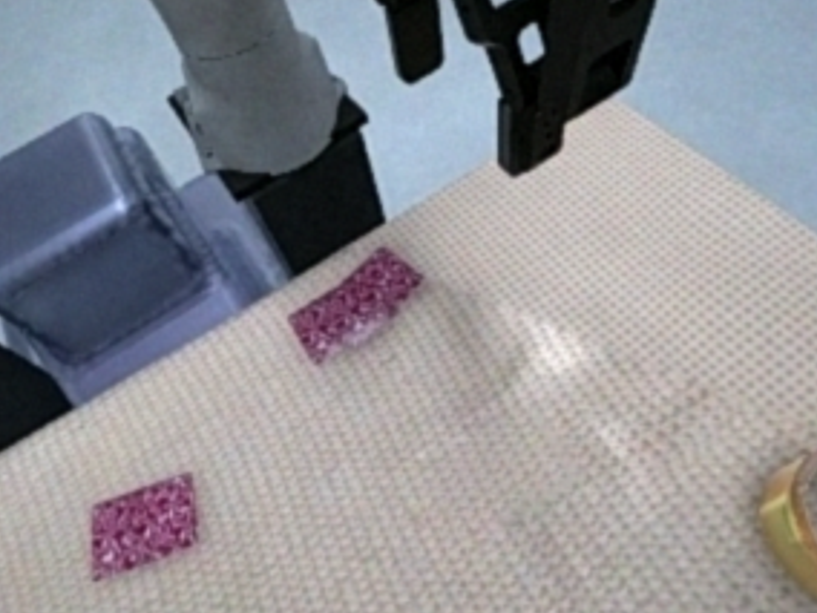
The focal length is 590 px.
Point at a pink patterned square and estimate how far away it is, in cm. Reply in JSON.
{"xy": [168, 505], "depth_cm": 46.1}
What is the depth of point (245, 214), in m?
1.091
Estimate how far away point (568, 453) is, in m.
0.422
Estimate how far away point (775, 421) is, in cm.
40.4
